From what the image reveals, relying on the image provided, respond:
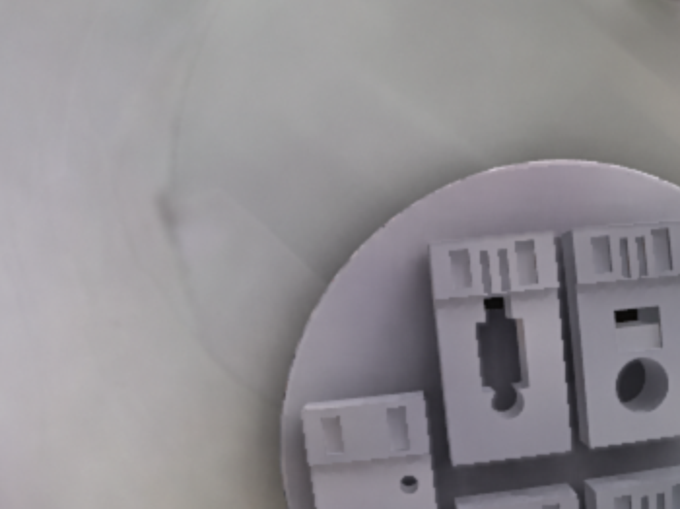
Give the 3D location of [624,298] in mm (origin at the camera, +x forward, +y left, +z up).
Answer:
(118, -48, -7)

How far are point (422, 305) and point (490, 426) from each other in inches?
0.94

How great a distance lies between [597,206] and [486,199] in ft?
0.066

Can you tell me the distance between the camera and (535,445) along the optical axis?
0.118 m

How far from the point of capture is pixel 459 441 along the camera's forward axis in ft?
0.391

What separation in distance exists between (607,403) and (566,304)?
1.9 centimetres

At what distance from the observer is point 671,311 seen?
11.7 centimetres

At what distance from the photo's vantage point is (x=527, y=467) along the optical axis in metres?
0.125

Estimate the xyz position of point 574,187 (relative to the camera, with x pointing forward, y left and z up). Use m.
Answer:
(0.127, -0.041, 0.012)

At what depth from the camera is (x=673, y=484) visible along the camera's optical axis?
0.114 m

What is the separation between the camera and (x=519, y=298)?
0.120m

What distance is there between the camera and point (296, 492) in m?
0.128

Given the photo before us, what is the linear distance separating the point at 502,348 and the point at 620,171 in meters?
0.039

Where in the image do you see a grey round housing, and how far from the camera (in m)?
(391,443), 0.120 m

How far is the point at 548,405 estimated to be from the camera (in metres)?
0.118
